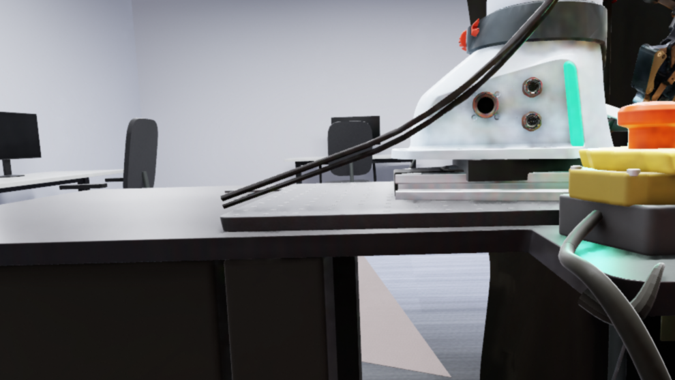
Say whether the point at (312,297) is located less than 70cm from the camera that shot this. Answer yes or no.
yes
Estimate how far from the lens the point at (616,48) is. Measure in centimeters. Tell me briefly.
Roughly 116.0cm.
Say how far the point at (520,172) is from the point at (270,305). Measure in centimeters. Tell me briefly.
24.1cm or so.
What depth would a depth sensor at the camera report for the point at (270,305) in centimeters? Tell me briefly.
About 39.9cm.
What depth does the camera see the point at (520,172) at in centimeters? Tell me briefly.
42.0cm from the camera.
Could you check which is nearer to the camera, the point at (604,174) or the point at (276,254)? Tell me briefly.
The point at (604,174), by the look of it.
please estimate depth for the point at (148,248)
Measure in centimeters. Tell me briefly.
39.9cm.
